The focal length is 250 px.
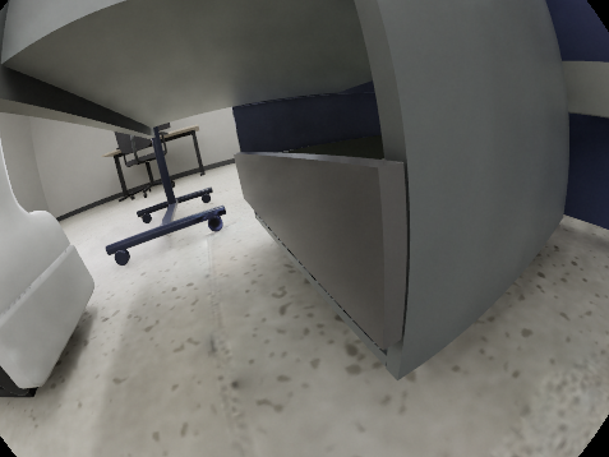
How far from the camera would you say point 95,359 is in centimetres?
31.9

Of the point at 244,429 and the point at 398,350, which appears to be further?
the point at 244,429

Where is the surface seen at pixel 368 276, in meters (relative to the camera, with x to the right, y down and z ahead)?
(0.042, 0.031, 0.159)

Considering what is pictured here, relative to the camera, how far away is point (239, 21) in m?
0.15

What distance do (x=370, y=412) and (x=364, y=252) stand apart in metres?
0.21

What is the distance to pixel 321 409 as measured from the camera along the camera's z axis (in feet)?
0.79

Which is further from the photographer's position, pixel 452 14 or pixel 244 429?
pixel 244 429

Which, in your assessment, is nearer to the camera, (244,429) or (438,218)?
(438,218)

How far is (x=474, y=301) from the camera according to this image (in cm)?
21.0

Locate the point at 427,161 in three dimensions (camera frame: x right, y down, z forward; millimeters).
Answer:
(70, -38, 129)

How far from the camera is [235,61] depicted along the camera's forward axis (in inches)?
9.87

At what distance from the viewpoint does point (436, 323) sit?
18.6cm

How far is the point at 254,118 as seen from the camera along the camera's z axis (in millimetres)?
628

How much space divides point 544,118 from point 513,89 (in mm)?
130

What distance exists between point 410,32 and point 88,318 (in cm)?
77.5

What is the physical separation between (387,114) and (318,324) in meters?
0.34

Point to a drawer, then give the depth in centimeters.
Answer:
[324,192], 18.4 centimeters

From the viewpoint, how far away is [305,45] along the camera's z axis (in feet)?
0.78
